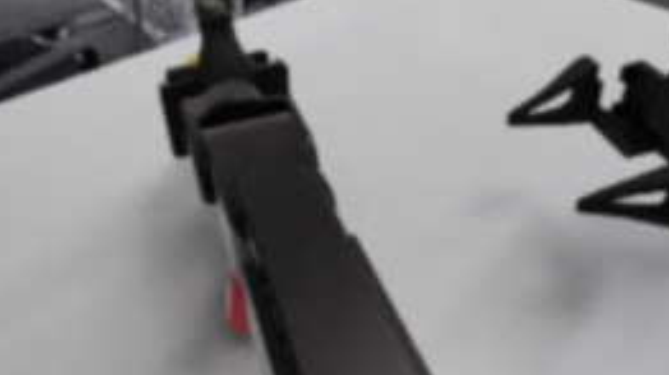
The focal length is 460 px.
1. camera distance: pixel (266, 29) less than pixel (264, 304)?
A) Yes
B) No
B) No
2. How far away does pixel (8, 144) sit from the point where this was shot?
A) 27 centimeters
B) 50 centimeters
B) 50 centimeters
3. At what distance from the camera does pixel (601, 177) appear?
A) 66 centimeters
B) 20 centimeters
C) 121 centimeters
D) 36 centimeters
A) 66 centimeters
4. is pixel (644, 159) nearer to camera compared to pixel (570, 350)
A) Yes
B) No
B) No
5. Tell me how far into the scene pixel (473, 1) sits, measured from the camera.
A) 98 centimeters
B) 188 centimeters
A) 98 centimeters
